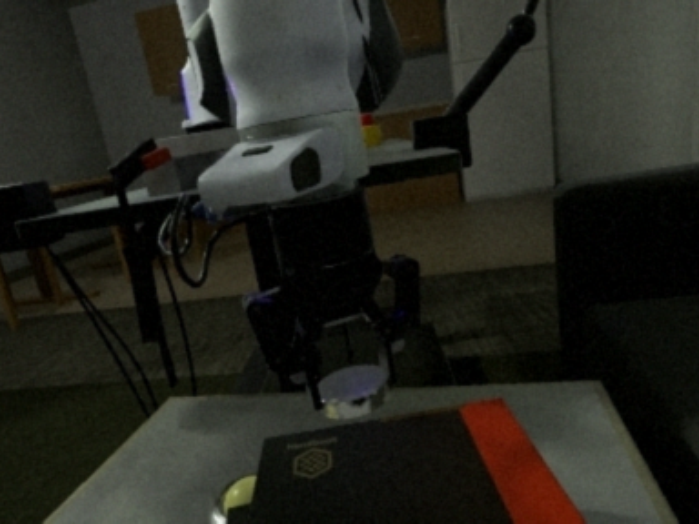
Can you tell how far the silver disc near (350,397) is from the camera, in mm? Digits only. 385
Give me the depth of the surface at (579,433). Measure in mm. Digits only. 470
Identify the one closer to the camera: the surface at (430,390) or the surface at (503,290). surface at (430,390)
Depth to the surface at (577,228), please. Measure in mm. Digits only. 820
